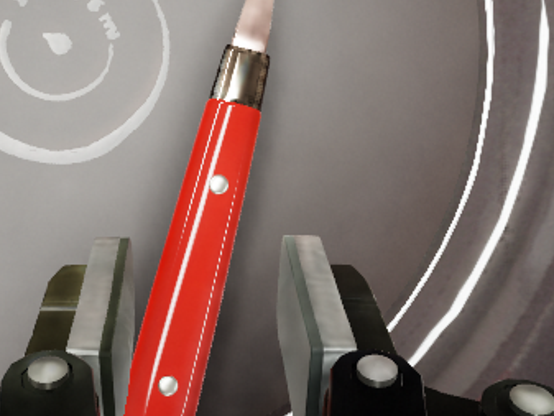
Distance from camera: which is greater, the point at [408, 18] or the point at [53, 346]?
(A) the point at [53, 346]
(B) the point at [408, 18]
B
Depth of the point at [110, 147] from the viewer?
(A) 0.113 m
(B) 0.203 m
B
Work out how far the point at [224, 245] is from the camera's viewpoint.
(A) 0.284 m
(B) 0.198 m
B
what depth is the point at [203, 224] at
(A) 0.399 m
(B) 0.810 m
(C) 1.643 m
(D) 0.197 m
D
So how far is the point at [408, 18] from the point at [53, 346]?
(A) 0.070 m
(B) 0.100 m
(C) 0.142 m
C
